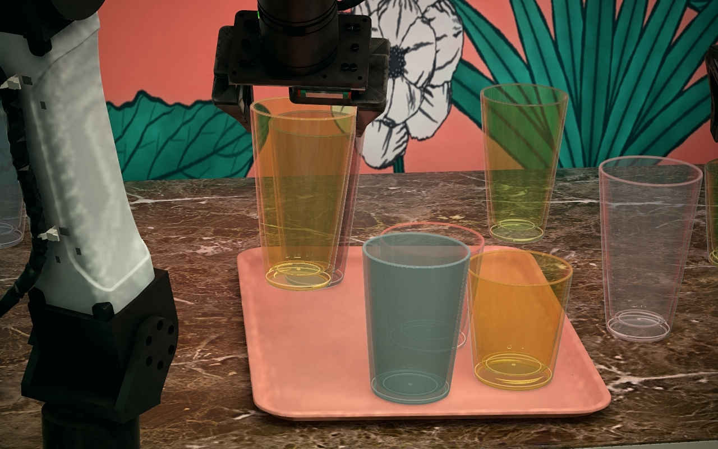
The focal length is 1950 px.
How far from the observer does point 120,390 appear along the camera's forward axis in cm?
121.5

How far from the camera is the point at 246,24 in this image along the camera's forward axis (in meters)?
1.447

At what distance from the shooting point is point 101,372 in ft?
4.028

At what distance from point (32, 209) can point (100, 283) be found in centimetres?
6.5

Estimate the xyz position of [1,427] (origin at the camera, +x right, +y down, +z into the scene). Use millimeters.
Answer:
(-257, 146, 1408)

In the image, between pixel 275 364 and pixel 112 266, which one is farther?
pixel 275 364

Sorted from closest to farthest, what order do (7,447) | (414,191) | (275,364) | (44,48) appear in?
(44,48), (7,447), (275,364), (414,191)

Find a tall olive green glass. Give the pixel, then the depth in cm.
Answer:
[524, 128], 178.8 cm

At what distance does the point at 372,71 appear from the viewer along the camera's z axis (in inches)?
57.08

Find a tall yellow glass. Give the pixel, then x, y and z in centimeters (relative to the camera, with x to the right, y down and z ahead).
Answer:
(307, 136), at (-3.9, -6.6, 146.8)

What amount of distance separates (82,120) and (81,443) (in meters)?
0.210

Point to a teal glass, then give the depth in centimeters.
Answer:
(417, 316), 142.7 centimeters

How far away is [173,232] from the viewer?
1840 mm

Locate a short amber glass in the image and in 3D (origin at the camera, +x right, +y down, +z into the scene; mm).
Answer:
[526,314], at (125, 67, 1460)

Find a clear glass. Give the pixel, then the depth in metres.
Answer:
(667, 193), 1.548 metres

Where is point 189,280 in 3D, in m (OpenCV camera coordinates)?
(-0.148, 0.049, 1.714)

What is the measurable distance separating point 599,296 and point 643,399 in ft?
0.747

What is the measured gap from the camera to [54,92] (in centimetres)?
112.7

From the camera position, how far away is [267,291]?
5.532 ft

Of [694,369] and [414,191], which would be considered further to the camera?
[414,191]

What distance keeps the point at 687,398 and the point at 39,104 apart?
0.602 m

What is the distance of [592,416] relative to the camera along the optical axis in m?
1.457
